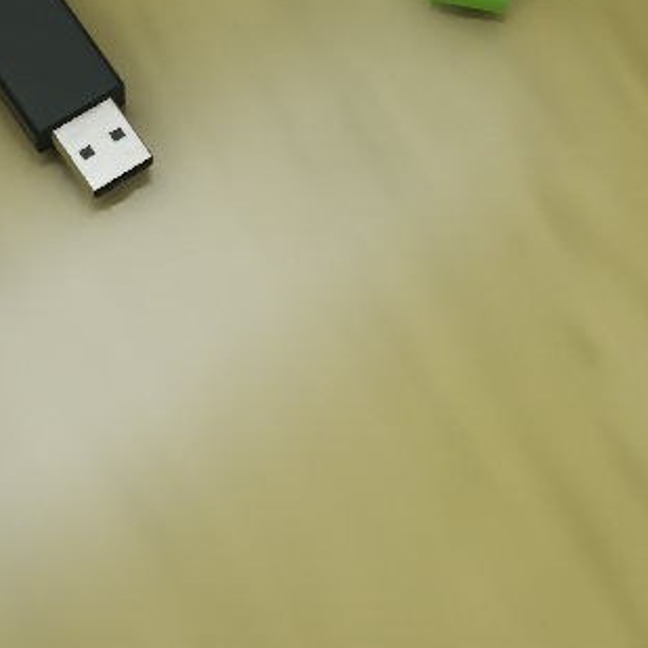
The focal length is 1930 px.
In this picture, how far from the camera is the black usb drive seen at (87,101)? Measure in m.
0.324 m or so.

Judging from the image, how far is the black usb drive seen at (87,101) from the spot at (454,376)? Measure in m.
It's about 0.077 m.

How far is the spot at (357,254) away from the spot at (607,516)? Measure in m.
About 0.061 m apart.

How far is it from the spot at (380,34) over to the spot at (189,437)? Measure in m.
Straight line: 0.080 m.

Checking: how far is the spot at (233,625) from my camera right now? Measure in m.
Roughly 0.312 m.

